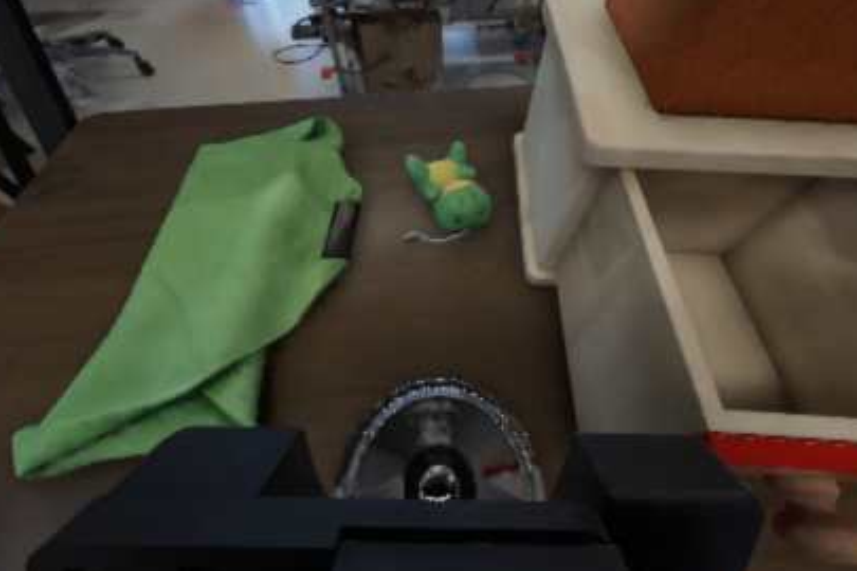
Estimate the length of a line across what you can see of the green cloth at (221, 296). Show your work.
Physical span ≈ 24.8 cm
Endpoints: (116, 458), (334, 123)
Apparent span = √((334 − 116)² + (458 − 123)²) = 400 px
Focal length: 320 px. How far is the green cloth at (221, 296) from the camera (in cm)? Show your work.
Distance from the camera = focal length × physical span / apparent span = 320 × 24.8 / 400 = 19.8 cm
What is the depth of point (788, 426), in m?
0.078
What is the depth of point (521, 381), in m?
0.176
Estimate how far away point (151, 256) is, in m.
0.204
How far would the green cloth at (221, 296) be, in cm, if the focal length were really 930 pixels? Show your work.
Distance from the camera = focal length × physical span / apparent span = 930 × 24.8 / 400 = 57.7 cm
